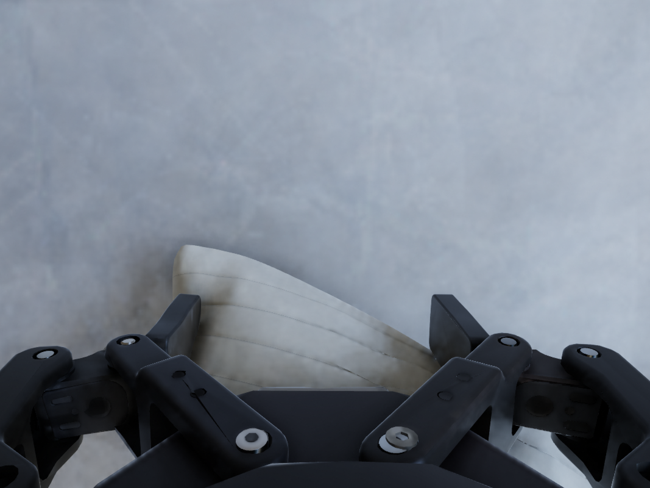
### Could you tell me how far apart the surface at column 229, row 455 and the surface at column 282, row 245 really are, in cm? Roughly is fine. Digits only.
14

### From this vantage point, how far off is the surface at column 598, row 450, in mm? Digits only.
116

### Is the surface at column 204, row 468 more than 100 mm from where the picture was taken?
No.

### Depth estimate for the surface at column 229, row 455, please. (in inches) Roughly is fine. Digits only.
3

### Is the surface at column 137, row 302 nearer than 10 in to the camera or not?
Yes.

